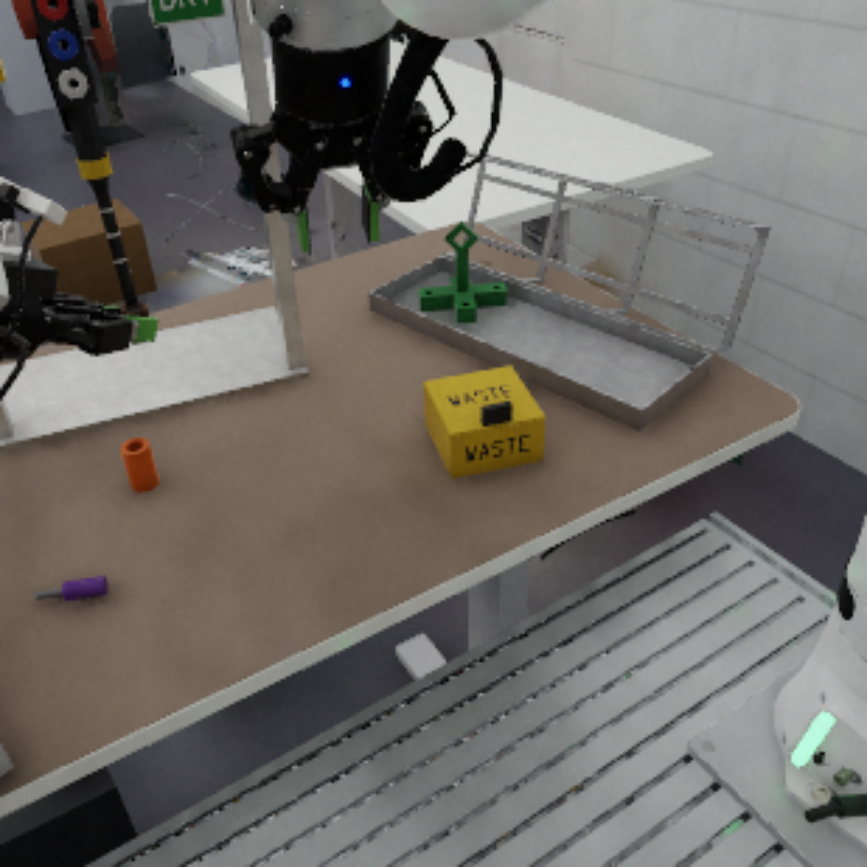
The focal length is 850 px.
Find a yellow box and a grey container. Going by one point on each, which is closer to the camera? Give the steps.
Yellow box: pixel (495, 419), depth ≈ 78.1 cm
Grey container: pixel (638, 371), depth ≈ 92.5 cm
Depths: 78.1 < 92.5
Closer: yellow box
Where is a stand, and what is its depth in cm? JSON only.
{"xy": [37, 411], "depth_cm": 93.4}
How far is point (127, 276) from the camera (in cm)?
81.1
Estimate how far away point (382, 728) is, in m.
0.77
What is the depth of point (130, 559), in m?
0.75
